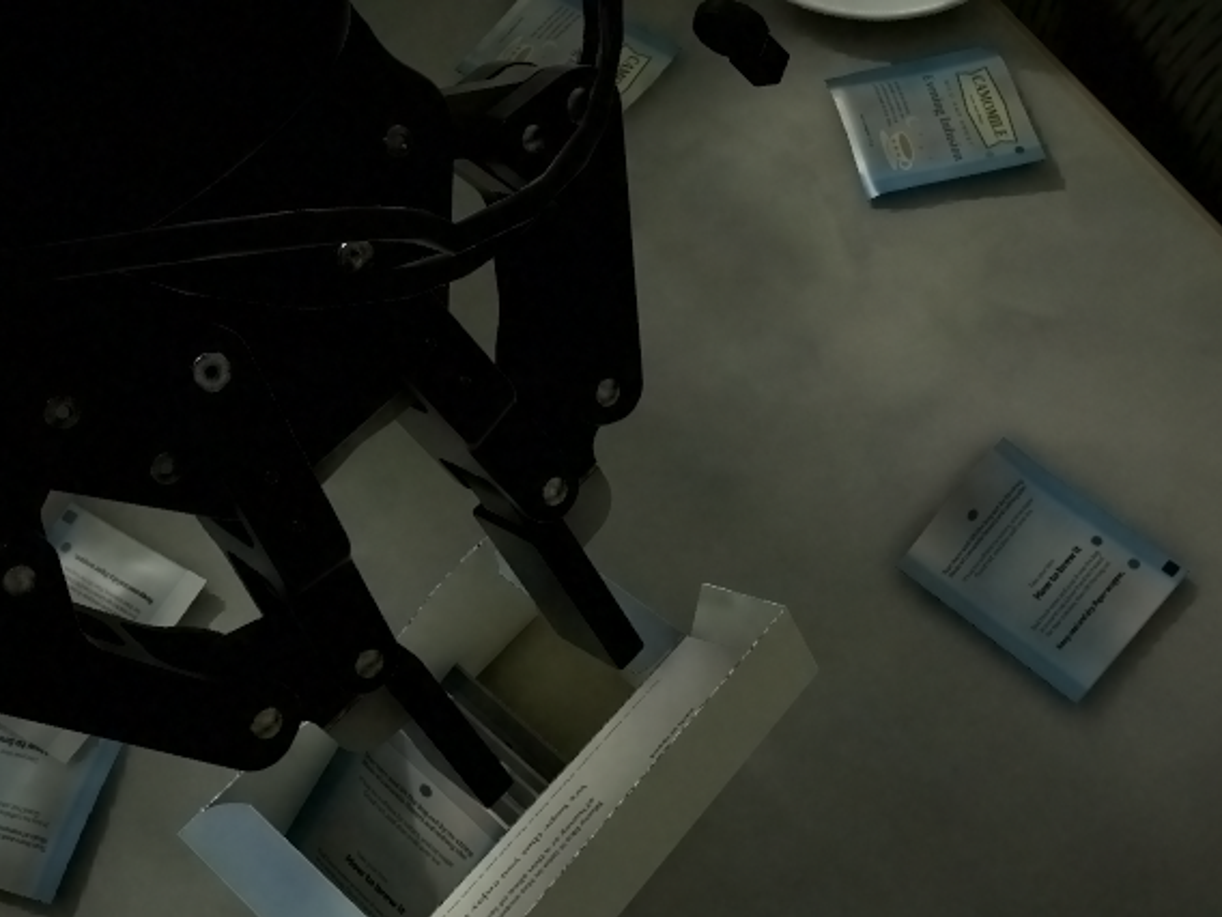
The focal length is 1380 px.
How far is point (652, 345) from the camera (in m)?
0.527
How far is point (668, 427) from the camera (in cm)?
51.0
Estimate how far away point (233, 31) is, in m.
0.158
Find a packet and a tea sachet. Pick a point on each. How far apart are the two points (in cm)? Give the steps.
Packet: pixel (982, 543), depth ≈ 47.8 cm
Tea sachet: pixel (934, 138), depth ≈ 56.3 cm
Offset across the image ≈ 16.3 cm
Depth offset = 56.3 - 47.8 = 8.5 cm
Total distance = sqrt(offset across the image^2 + depth offset^2) = sqrt(16.3^2 + 8.5^2) = 18.4 cm
